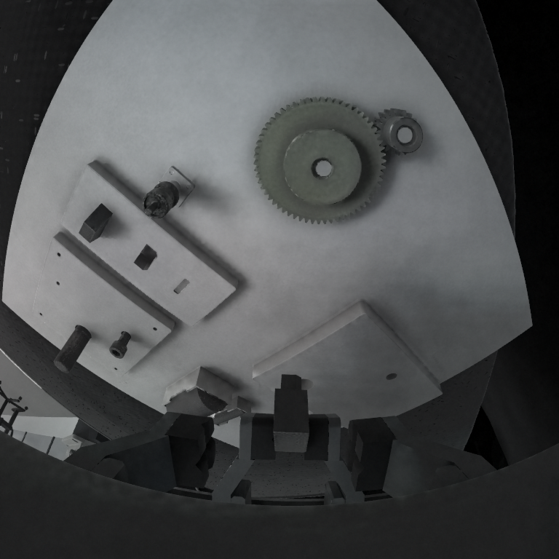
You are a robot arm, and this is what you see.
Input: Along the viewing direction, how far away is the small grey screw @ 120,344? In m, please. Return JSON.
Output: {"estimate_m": 0.187}
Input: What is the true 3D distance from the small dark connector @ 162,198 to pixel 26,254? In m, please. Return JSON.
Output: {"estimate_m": 0.164}
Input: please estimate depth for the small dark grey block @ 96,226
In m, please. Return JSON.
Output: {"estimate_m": 0.132}
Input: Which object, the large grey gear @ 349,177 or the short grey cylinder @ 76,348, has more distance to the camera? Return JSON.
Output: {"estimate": "short grey cylinder"}
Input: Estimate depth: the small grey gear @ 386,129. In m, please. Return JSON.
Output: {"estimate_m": 0.107}
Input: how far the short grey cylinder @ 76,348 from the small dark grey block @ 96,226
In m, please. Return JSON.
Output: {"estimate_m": 0.119}
